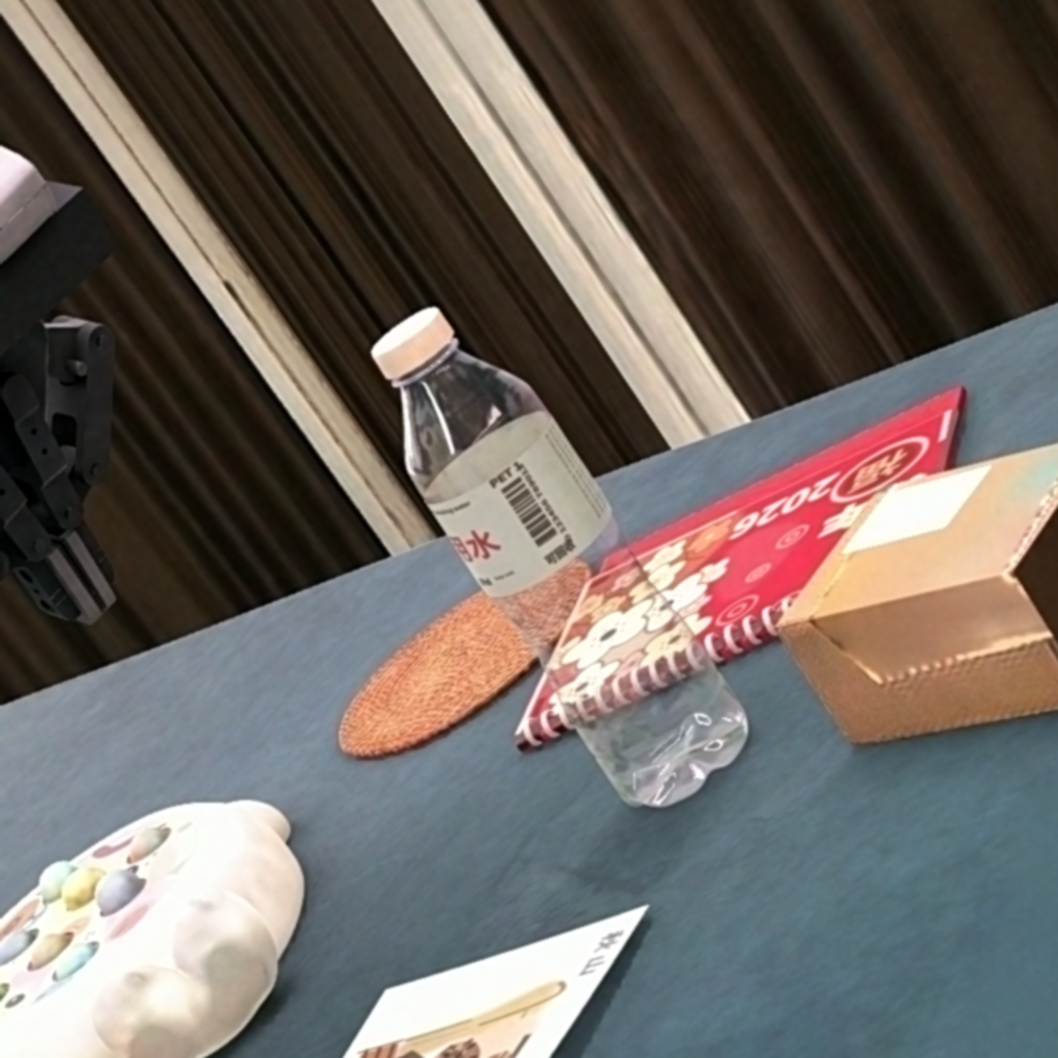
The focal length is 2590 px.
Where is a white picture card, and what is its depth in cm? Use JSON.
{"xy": [460, 1021], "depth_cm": 98.2}
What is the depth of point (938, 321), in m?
1.74
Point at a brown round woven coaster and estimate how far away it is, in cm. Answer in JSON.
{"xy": [465, 659], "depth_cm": 132.5}
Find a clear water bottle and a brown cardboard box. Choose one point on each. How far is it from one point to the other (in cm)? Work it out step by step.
Clear water bottle: pixel (688, 728), depth ≈ 102.7 cm
Brown cardboard box: pixel (969, 557), depth ≈ 92.2 cm
Gap across the image ≈ 11.9 cm
Depth gap = 102.7 − 92.2 = 10.5 cm
Distance = √(gap across the image² + depth gap²) = √(11.9² + 10.5²) = 15.9 cm
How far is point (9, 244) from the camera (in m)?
0.81
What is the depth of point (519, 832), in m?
1.11
